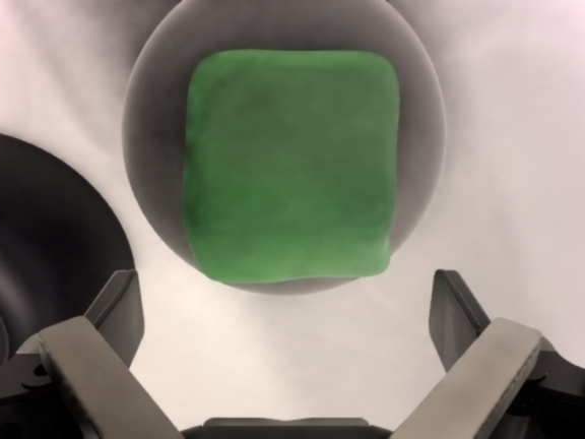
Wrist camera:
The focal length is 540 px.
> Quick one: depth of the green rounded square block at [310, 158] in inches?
7.3 inches
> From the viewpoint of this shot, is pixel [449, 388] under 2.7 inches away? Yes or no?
no
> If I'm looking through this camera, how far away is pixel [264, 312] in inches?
13.3 inches
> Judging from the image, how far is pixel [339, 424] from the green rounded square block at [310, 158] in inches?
4.1 inches
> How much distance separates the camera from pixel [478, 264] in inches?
12.7 inches
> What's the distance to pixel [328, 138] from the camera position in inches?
7.4 inches
